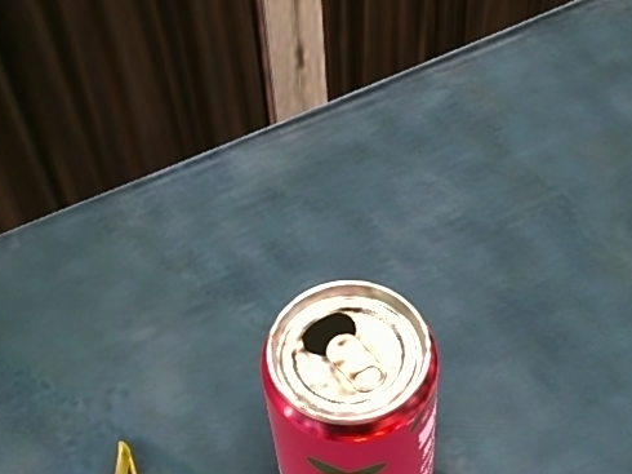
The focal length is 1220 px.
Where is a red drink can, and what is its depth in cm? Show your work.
Pixel: (377, 382)
Endpoints: (268, 409), (435, 409)
Size in the image = 435 − 268 = 167 px
True size ≈ 5.0 cm
Distance = focal length × true size / size in the image = 1220 × 5.0 / 167 = 36.5 cm
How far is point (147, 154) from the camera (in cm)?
94.6
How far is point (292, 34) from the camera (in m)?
0.910
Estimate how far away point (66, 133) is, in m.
0.890
